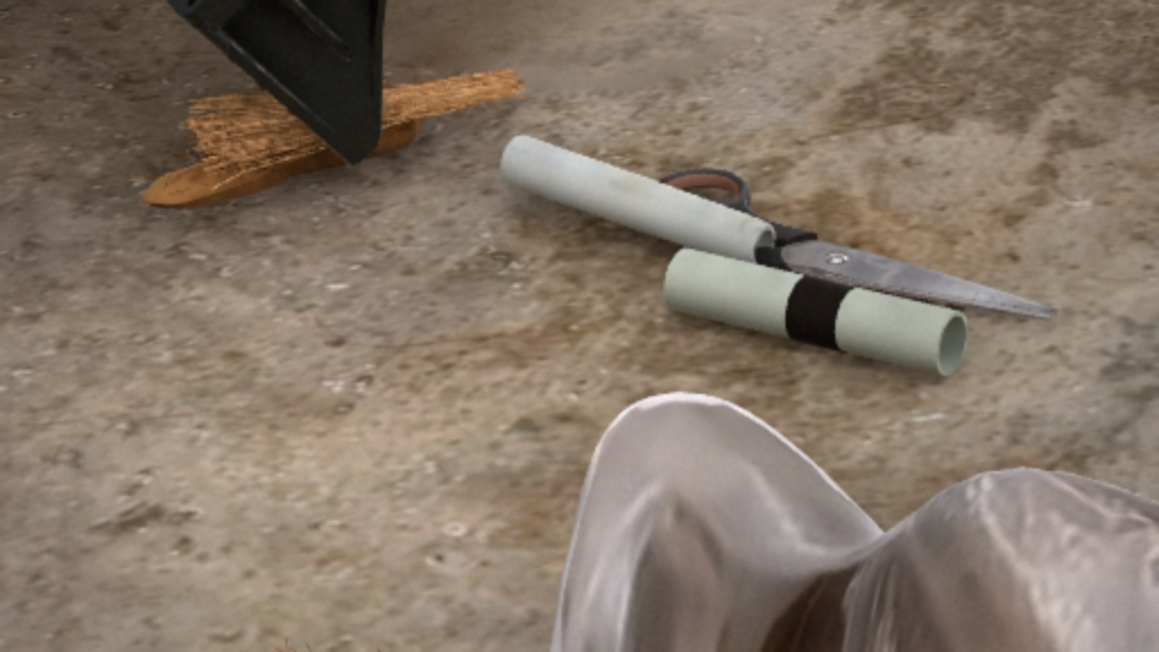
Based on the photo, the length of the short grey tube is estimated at 3.5 in.
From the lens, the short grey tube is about 37.5 in away.
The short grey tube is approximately 0.7 in in width.
